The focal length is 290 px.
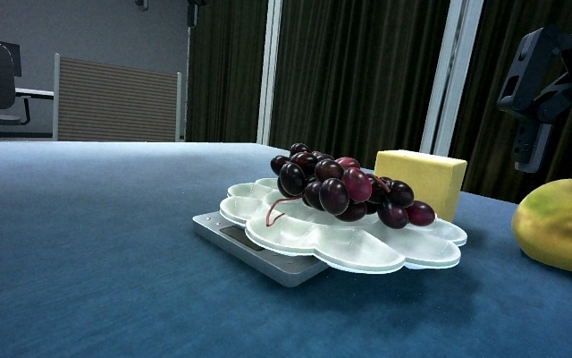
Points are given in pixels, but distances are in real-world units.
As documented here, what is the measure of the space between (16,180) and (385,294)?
1.160 ft

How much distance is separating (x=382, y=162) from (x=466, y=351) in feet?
0.607

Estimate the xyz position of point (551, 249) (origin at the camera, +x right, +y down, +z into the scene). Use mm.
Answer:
(205, 54, 227)

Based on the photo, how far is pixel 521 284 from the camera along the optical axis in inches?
8.03

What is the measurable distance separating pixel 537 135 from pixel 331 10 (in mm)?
661

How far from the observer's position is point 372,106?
2.311 feet

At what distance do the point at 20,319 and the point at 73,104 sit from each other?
137.8 centimetres

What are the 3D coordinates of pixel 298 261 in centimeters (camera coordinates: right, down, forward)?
(0.8, 5.0, 17.7)

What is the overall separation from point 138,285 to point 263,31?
0.882 m

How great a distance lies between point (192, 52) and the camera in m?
1.257

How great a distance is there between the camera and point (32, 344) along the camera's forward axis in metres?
0.112

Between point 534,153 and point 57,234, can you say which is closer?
point 57,234

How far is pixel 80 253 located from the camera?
0.579ft

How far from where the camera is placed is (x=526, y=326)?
0.158m

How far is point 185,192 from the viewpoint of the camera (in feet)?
1.040

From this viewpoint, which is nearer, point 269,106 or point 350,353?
point 350,353

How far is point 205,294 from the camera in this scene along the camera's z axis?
0.152 meters

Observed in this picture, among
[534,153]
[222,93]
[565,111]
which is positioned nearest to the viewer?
[534,153]

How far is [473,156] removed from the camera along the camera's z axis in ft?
1.944

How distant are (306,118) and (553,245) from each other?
2.170 ft

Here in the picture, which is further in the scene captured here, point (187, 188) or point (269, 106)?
point (269, 106)

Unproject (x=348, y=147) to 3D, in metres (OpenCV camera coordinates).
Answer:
(0.159, -0.081, 0.755)

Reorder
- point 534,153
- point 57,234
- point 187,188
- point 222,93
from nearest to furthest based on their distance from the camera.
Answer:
point 57,234, point 534,153, point 187,188, point 222,93
